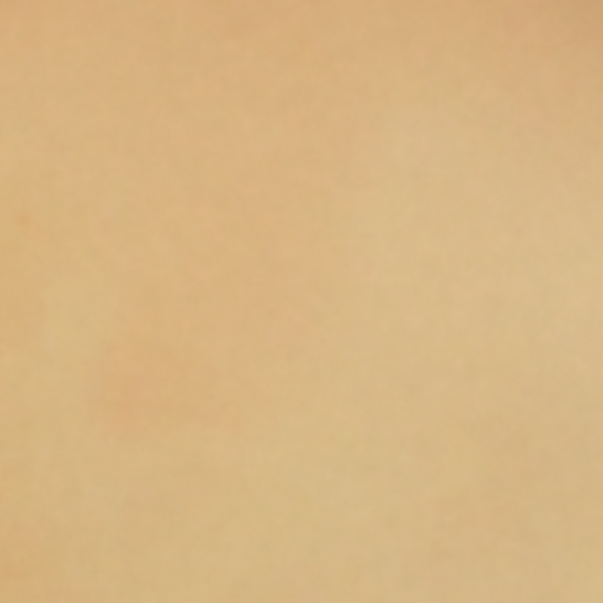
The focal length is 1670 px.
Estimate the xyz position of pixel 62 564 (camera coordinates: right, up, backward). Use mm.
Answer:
(-20, -22, -146)

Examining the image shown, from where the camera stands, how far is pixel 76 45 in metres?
0.144

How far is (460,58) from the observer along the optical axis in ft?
0.468

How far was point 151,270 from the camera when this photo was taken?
5.68 inches

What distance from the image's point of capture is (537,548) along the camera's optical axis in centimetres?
14.4

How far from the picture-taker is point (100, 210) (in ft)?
0.474

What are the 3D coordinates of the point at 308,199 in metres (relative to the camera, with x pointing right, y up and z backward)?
(0.001, 0.009, -0.144)

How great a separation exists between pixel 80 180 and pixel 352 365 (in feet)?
0.093

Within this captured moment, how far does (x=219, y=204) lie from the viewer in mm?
144

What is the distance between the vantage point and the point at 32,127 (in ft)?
0.473

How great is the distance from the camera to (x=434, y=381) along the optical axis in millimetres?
144

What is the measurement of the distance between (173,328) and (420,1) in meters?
0.035

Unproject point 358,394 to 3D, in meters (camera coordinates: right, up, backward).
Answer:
(0.005, -0.008, -0.144)

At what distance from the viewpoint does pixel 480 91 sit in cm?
14.3
